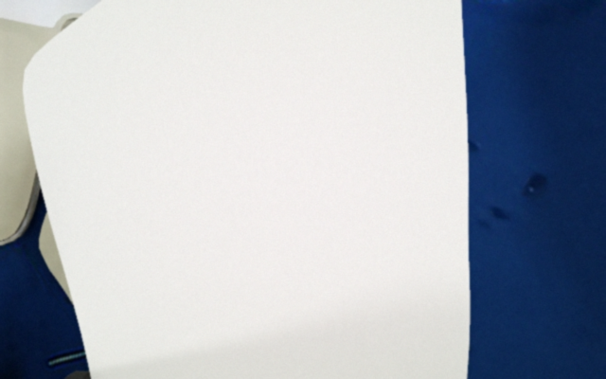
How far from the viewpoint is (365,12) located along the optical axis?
0.117 metres

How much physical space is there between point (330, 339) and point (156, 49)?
0.056m

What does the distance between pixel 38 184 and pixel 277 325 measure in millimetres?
198

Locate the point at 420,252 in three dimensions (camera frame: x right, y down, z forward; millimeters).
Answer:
(20, 10, 112)

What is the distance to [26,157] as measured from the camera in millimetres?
275

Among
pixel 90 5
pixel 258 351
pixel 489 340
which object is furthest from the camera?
pixel 90 5

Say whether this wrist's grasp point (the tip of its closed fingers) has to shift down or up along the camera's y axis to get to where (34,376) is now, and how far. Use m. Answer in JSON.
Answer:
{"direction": "down", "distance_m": 0.040}

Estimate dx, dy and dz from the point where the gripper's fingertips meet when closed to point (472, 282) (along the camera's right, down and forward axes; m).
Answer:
(0.066, -0.003, 0.129)

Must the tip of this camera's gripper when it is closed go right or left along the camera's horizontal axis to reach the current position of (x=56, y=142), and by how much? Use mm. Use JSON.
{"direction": "left", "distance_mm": 35}

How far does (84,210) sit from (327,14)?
2.06 inches

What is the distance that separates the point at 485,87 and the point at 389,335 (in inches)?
6.16

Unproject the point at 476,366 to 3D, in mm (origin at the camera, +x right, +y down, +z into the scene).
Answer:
(62, 63, 240)

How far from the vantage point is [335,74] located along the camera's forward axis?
0.377ft

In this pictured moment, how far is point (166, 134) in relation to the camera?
0.367ft

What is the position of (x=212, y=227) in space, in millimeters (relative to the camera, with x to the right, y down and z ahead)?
(-15, 6, 111)

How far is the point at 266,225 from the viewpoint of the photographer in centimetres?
11.1

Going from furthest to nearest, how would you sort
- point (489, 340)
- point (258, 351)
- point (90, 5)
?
point (90, 5) > point (489, 340) > point (258, 351)

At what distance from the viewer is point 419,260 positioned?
0.112 m

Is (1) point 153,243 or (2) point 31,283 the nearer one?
(1) point 153,243

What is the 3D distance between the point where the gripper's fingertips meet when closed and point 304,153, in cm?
4.2

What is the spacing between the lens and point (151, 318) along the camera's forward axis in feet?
0.355

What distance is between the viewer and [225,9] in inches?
4.53

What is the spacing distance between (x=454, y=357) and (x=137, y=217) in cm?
5.7

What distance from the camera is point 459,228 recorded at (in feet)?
0.372

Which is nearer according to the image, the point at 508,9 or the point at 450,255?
the point at 450,255

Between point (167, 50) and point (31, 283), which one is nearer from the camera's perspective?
point (167, 50)

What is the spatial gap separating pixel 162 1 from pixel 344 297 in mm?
58
